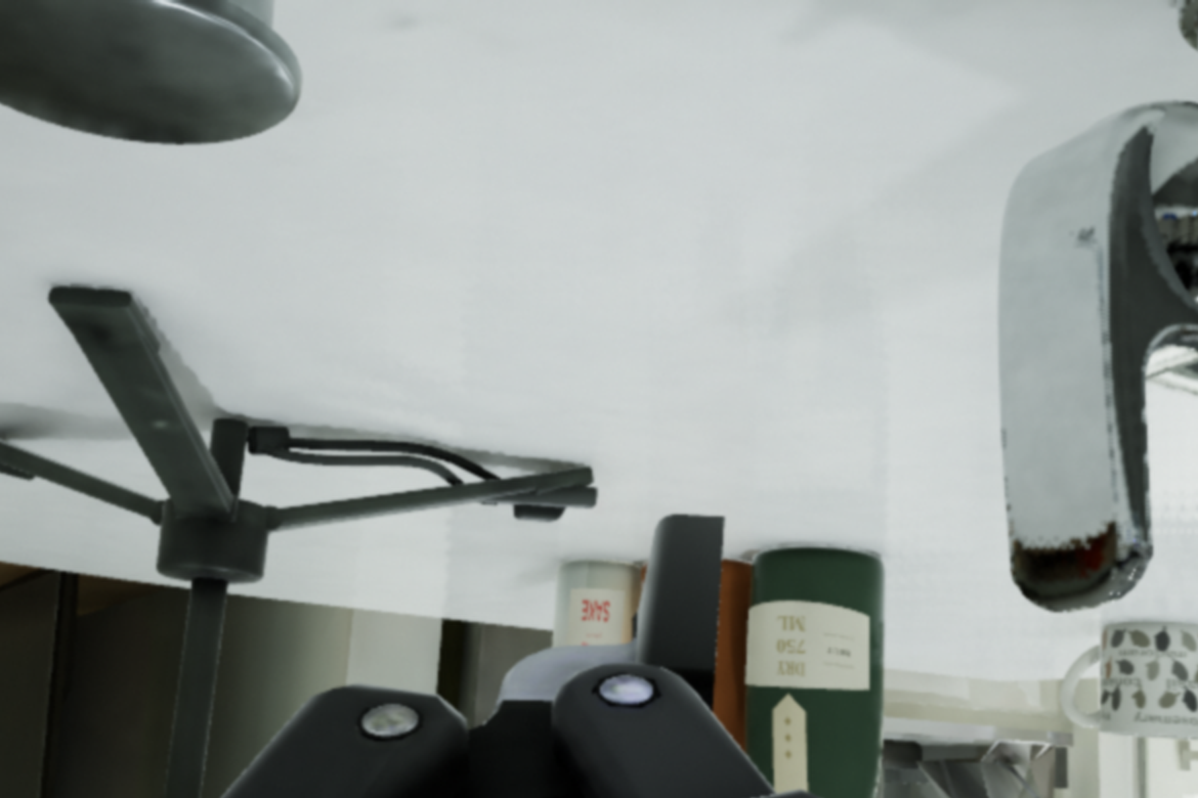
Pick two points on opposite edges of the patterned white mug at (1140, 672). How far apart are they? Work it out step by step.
True span ≈ 9.2 cm
Edge pixels: (1140, 621), (1140, 737)
Apparent span = 737 - 621 = 116 px
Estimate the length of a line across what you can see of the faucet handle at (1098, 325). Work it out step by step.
True span ≈ 7.4 cm
Edge pixels: (1010, 556), (1185, 101)
Apparent span = sqrt((1185 - 1010)^2 + (556 - 101)^2) = 487 px
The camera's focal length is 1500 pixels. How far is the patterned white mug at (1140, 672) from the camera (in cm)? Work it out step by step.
Depth = focal length * true span / apparent span = 1500 * 9.2 / 116 = 119.0 cm
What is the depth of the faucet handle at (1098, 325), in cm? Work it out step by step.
Depth = focal length * true span / apparent span = 1500 * 7.4 / 487 = 22.8 cm
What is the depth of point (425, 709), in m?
0.117
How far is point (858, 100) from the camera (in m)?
0.336
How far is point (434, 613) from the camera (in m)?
1.452
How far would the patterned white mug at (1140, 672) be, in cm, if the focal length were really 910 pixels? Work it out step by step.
Depth = focal length * true span / apparent span = 910 * 9.2 / 116 = 72.2 cm
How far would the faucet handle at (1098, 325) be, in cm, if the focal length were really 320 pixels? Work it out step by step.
Depth = focal length * true span / apparent span = 320 * 7.4 / 487 = 4.9 cm
